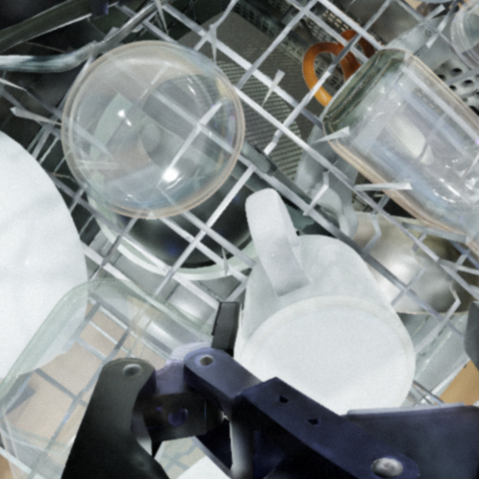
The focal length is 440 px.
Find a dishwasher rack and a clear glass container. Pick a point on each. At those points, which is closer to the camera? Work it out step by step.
Dishwasher rack: pixel (316, 187), depth ≈ 32.3 cm
Clear glass container: pixel (133, 122), depth ≈ 14.4 cm
Depths: 14.4 < 32.3
Answer: clear glass container
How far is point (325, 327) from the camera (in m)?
0.18
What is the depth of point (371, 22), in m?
0.29
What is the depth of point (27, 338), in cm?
20.6
